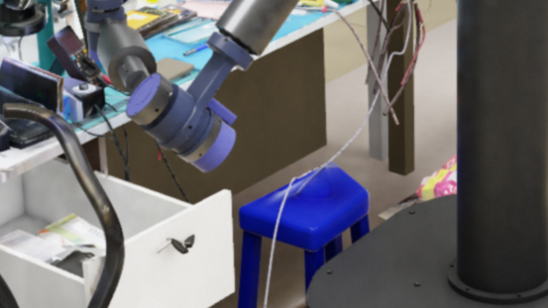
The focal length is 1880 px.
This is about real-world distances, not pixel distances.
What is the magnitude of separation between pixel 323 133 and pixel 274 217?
1401 millimetres

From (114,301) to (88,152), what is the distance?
0.420m

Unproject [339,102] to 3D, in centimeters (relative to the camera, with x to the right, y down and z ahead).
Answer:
(17.7, -13.9, 507.0)

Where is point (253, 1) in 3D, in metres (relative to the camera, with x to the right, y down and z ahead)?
(-0.029, -0.210, 2.580)

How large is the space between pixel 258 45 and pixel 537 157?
0.718 meters

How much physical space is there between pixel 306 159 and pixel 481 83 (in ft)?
5.579

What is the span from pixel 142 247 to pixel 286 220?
1.808 ft

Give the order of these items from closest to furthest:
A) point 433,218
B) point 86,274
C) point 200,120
point 200,120 → point 86,274 → point 433,218

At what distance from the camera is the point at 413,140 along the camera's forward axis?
461.8 centimetres

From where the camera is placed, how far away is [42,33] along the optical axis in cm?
332.1

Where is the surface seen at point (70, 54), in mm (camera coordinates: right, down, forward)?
(-350, -171, 3229)

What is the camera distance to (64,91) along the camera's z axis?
10.430 feet

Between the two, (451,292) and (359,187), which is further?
(359,187)

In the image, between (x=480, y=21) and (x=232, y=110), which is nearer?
(x=480, y=21)

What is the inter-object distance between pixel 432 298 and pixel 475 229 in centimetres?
14.6

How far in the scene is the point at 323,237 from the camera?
11.089ft

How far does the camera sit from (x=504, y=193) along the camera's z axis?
3126 mm

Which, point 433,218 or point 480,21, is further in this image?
point 433,218

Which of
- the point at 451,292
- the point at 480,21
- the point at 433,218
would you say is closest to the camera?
the point at 480,21

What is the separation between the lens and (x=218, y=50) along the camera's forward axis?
8.468 ft

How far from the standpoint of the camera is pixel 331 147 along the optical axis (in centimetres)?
480.3

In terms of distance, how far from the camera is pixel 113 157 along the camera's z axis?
4.183 meters

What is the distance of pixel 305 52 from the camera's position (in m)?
4.652
